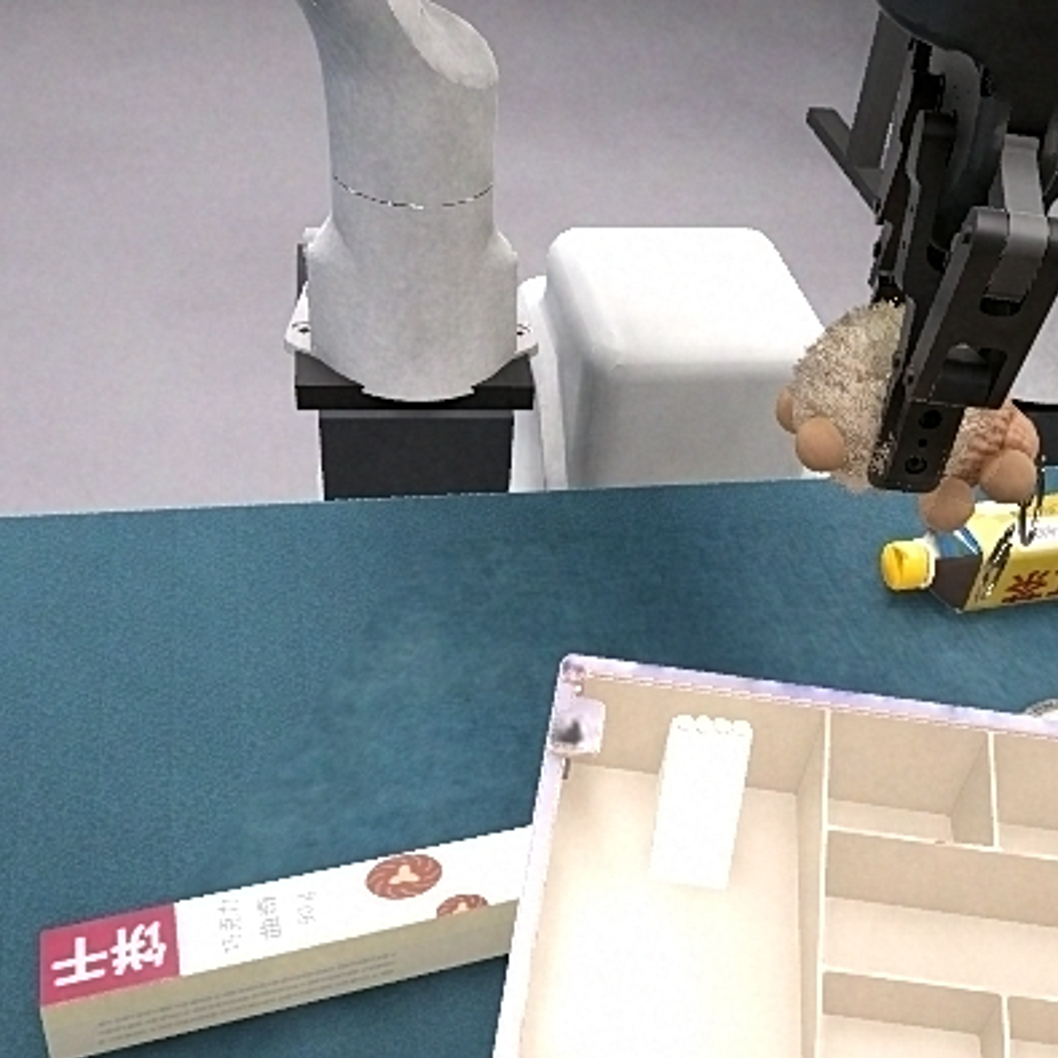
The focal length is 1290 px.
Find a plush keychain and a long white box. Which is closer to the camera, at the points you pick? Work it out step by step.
Plush keychain: pixel (850, 354), depth: about 37.8 cm
Long white box: pixel (210, 965), depth: about 55.3 cm
Compare the depths: 37.8 < 55.3
Answer: plush keychain
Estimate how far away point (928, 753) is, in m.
0.44
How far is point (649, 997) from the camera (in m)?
0.40
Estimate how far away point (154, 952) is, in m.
0.56
